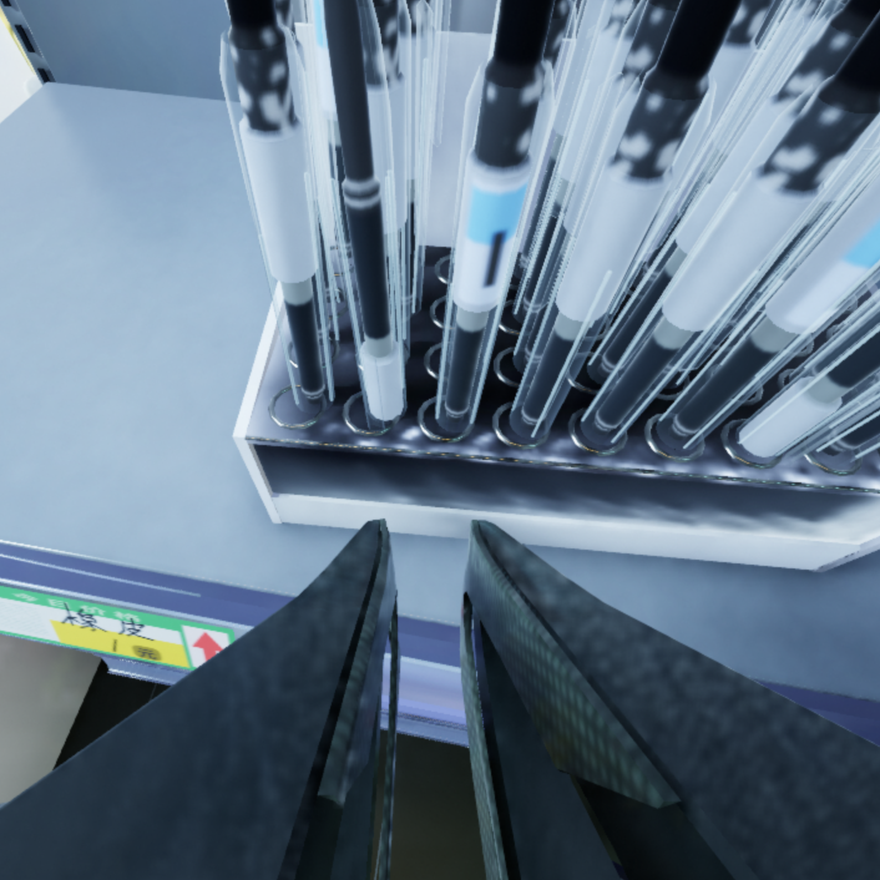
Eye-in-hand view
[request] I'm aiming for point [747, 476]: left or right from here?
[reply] It's right for point [747, 476].
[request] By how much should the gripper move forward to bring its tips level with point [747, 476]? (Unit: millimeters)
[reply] Approx. 34 millimeters.
